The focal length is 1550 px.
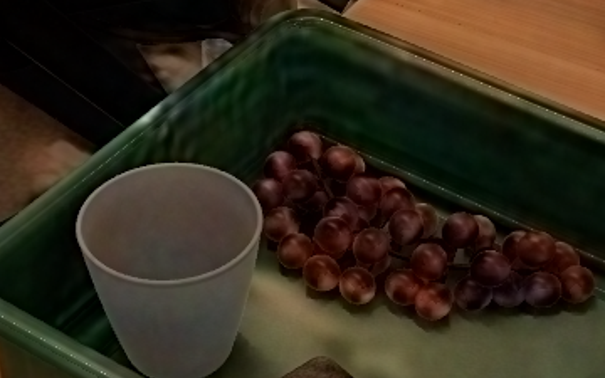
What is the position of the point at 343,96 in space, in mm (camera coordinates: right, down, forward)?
(23, -51, 855)

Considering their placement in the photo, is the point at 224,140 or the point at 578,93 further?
the point at 578,93

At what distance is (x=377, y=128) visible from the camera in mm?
851

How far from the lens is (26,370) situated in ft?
2.273

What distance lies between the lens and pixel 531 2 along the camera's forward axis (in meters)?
0.989

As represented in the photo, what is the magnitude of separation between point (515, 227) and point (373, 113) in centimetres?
10.1

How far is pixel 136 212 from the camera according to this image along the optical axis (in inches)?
28.89

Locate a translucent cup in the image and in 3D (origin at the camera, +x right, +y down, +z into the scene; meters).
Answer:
[150, 252], at (-0.073, 0.031, 0.746)

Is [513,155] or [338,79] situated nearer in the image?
[513,155]

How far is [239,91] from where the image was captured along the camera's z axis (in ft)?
2.687

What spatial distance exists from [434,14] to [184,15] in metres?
0.828

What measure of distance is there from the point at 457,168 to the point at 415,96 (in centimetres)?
4.5

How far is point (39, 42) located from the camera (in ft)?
4.998

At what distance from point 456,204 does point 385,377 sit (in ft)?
0.432

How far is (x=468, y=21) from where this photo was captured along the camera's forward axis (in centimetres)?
97.3

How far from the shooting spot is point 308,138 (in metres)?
0.844

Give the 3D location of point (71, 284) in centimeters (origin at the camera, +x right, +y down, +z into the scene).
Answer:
(-11.1, 4.6, 74.8)
